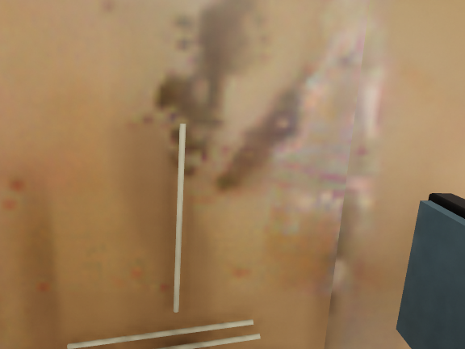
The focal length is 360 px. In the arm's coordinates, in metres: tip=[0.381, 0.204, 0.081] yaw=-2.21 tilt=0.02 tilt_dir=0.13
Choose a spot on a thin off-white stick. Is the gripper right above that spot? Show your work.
Thin off-white stick: at (182, 179)
Spot straight below the gripper: (197, 196)
Offset right in the picture ≈ -0.005 m
Offset up in the picture ≈ 0.006 m
Picture right, in the arm's axes = (cos(yaw), sin(yaw)) = (cos(-2.21), sin(-2.21)) = (-0.597, -0.803)
Picture up, in the arm's axes = (-sin(yaw), cos(yaw)) = (0.803, -0.597)
Move = offset right · picture right + offset up · picture up = -0.005 · (-0.597, -0.803) + 0.006 · (0.803, -0.597) = (0.008, 0.000) m
New position = tip + move = (0.381, 0.204) + (0.008, 0.000) = (0.389, 0.204) m
Distance to move = √(0.008² + 0.000²) = 0.008 m
Lined up (within 0.02 m)? 0.008 < 0.02, so yes
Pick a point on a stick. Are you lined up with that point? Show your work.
Stick: at (245, 337)
Spot straight below the gripper: (197, 196)
Offset right in the picture ≈ 0.016 m
Offset up in the picture ≈ -0.049 m
Picture right, in the arm's axes = (cos(yaw), sin(yaw)) = (cos(-2.21), sin(-2.21)) = (-0.597, -0.803)
Picture up, in the arm's axes = (-sin(yaw), cos(yaw)) = (0.803, -0.597)
Move = offset right · picture right + offset up · picture up = 0.016 · (-0.597, -0.803) + (-0.049) · (0.803, -0.597) = (-0.049, 0.016) m
New position = tip + move = (0.381, 0.204) + (-0.049, 0.016) = (0.332, 0.220) m
Distance to move = √((-0.049)² + 0.016²) = 0.052 m
Lined up (within 0.02 m)? 0.052 ≥ 0.02, so no
